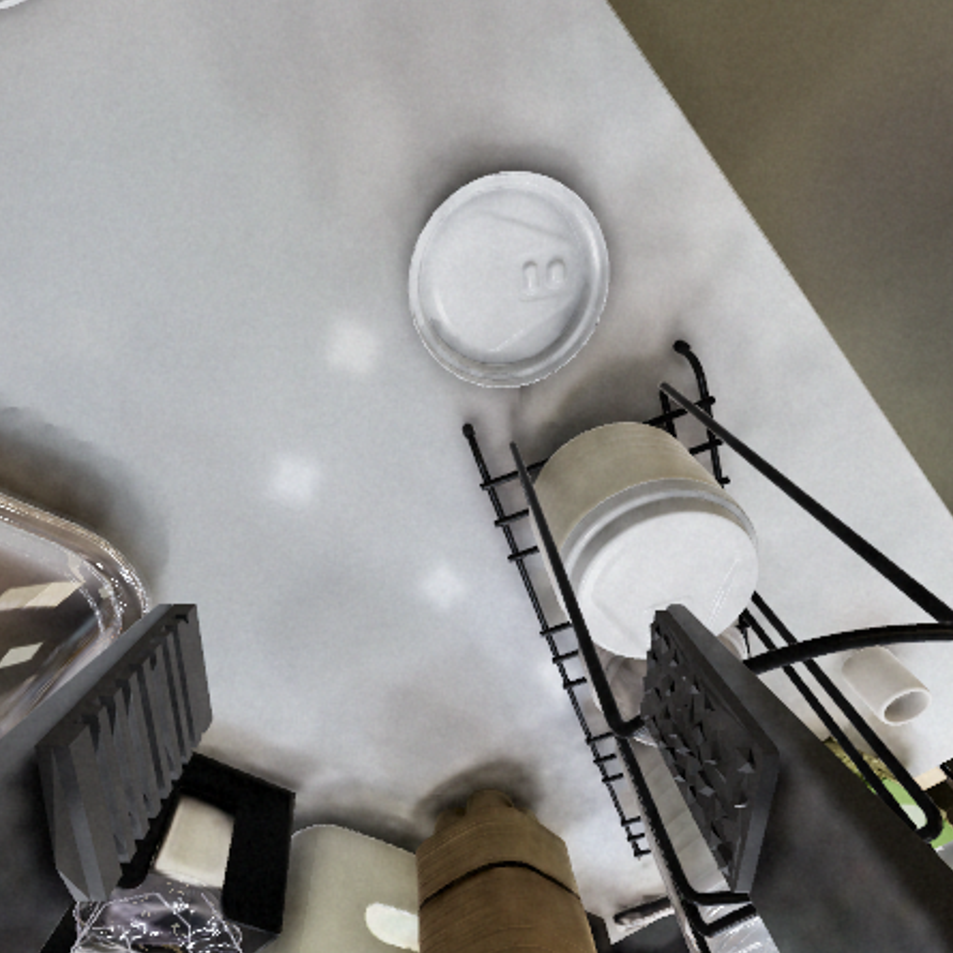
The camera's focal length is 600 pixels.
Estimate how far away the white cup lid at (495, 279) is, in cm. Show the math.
Actual size ≈ 9.4 cm
Endpoints: (409, 279), (608, 279)
Size in pixels = 608 - 409 = 199 px
Distance = focal length * actual size / size in pixels = 600 * 9.4 / 199 = 28.3 cm
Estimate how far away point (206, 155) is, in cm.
25.8
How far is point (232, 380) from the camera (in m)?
0.31
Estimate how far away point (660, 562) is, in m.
0.26
